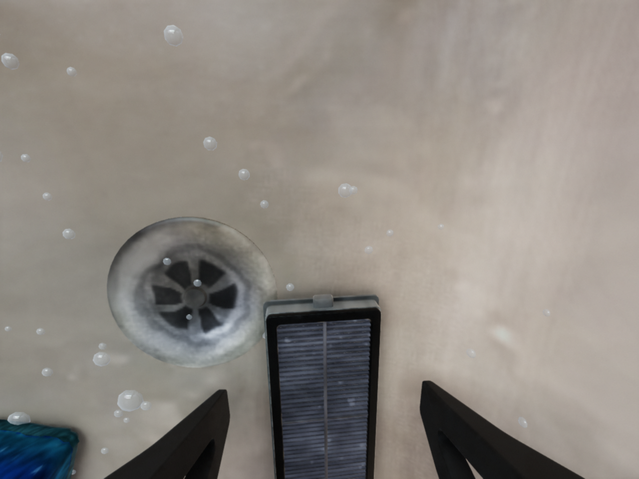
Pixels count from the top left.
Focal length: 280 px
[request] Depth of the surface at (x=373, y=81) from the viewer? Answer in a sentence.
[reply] The surface at (x=373, y=81) appears at a camera distance of 0.102 m.
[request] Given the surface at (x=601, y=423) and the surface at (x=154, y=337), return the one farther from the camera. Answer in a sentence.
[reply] Of the surface at (x=601, y=423) and the surface at (x=154, y=337), the more distant from the viewpoint is the surface at (x=154, y=337).
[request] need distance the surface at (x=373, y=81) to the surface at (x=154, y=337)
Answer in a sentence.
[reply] As the crow flies, the surface at (x=373, y=81) to the surface at (x=154, y=337) is 0.137 m.
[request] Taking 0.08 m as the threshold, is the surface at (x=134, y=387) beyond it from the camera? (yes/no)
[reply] yes
